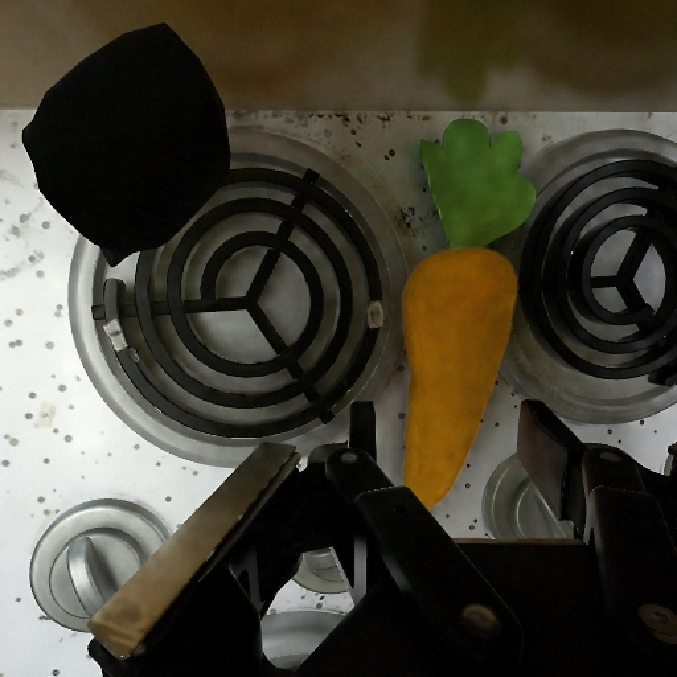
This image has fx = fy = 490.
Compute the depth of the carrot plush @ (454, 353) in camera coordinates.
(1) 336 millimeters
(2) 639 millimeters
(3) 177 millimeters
3

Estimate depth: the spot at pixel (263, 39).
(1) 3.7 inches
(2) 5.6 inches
2

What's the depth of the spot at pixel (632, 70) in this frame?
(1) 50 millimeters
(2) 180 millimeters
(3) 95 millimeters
2

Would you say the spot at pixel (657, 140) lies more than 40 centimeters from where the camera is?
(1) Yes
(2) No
2

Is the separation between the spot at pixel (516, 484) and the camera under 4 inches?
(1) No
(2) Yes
1

